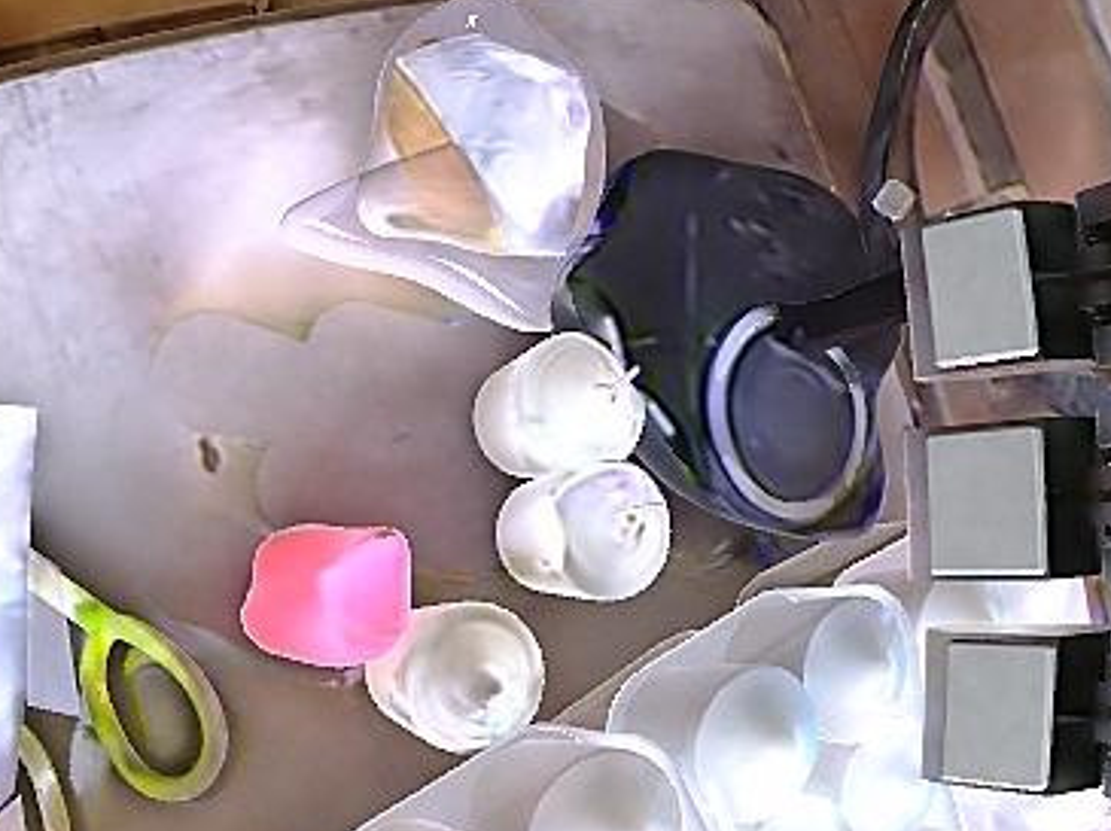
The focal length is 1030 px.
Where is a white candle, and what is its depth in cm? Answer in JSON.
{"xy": [534, 397], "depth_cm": 27.1}
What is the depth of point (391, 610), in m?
0.25
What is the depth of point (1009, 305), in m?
0.16
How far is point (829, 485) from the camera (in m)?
0.31
